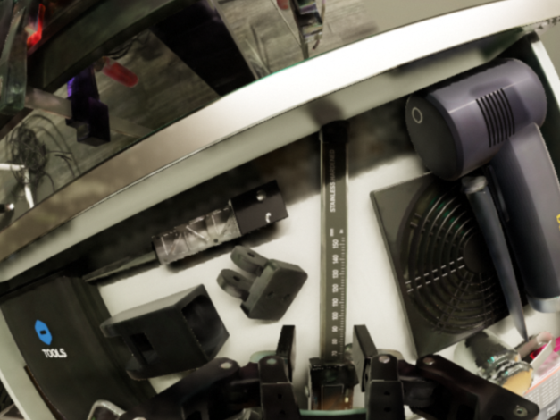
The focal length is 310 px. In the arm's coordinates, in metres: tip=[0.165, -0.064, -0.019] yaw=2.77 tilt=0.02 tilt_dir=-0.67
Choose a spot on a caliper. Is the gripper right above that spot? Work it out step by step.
Caliper: at (336, 359)
Going straight down, the gripper lands at: (322, 316)
Error right in the image ~ 0.010 m
Error up in the image ~ -0.034 m
Image right, in the arm's axes = (cos(yaw), sin(yaw)) = (cos(2.77), sin(2.77)) = (-0.932, 0.363)
Image up, in the arm's axes = (-sin(yaw), cos(yaw)) = (-0.363, -0.932)
Move = error right * image right + error up * image up = 0.010 * (-0.932, 0.363) + (-0.034) * (-0.363, -0.932) = (0.003, 0.035) m
Goal = tip + move = (0.165, -0.064) + (0.003, 0.035) = (0.168, -0.029) m
Distance to move = sqrt(0.003**2 + 0.035**2) = 0.035 m
Lined up (within 0.02 m)? 0.035 >= 0.02, so no
